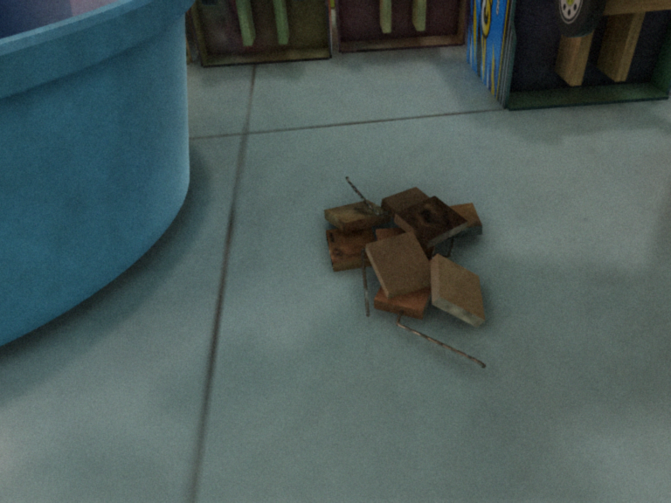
dist the surface at x=432, y=189 to the light brown square block @ x=449, y=283: 10.1 cm
depth reading for the light brown square block @ x=449, y=283: 20.9 cm
sensor-to-surface at x=598, y=43 distance: 36.7 cm
the surface at x=68, y=276 depth value: 22.0 cm
range to the surface at x=577, y=29: 29.0 cm
the surface at x=432, y=189 depth value: 29.6 cm
dist the surface at x=577, y=29 to the surface at x=68, y=276: 30.9 cm
